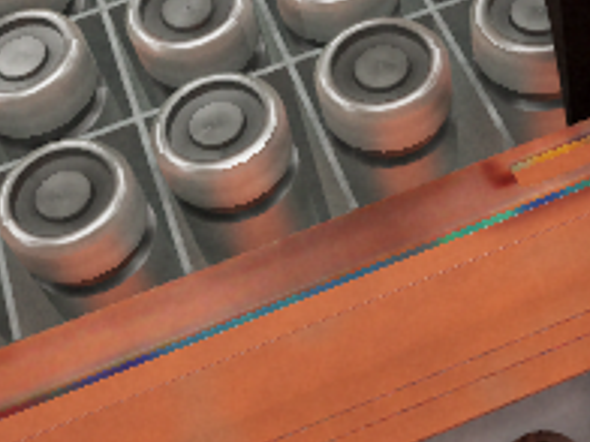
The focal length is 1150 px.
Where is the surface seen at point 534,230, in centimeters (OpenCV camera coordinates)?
(5.2, 0.2, 24.8)

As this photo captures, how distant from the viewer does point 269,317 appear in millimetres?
240

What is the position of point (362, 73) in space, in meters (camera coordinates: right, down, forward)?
(0.016, -0.035, 0.272)

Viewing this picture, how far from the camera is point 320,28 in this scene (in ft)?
0.959

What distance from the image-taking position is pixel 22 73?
29.2 cm

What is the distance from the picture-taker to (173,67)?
29.1cm

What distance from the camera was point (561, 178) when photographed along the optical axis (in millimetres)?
239

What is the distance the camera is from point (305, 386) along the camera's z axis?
0.296 meters

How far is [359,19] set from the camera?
0.290m

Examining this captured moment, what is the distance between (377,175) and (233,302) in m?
0.063

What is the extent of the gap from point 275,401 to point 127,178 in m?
0.071

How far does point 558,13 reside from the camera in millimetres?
237

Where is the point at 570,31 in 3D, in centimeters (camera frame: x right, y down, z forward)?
(5.9, -4.1, 24.0)

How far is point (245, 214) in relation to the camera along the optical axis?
27.9 centimetres

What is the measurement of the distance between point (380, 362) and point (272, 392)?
0.096ft
